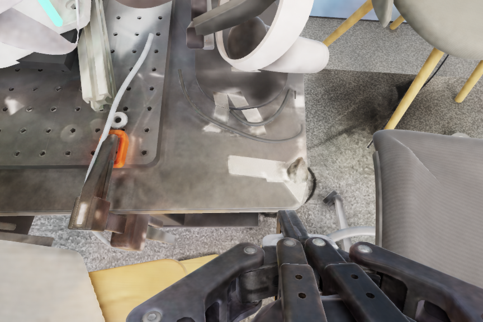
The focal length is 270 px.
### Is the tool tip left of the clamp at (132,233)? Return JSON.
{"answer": false}

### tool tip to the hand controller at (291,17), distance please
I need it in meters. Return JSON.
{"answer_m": 0.141}

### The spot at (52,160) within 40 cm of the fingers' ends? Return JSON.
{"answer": true}

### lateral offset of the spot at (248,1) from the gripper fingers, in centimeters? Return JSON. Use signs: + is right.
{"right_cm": -1.9}

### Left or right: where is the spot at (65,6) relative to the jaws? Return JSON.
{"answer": "left"}

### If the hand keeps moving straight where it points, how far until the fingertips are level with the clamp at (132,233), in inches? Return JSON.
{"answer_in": 5.1}

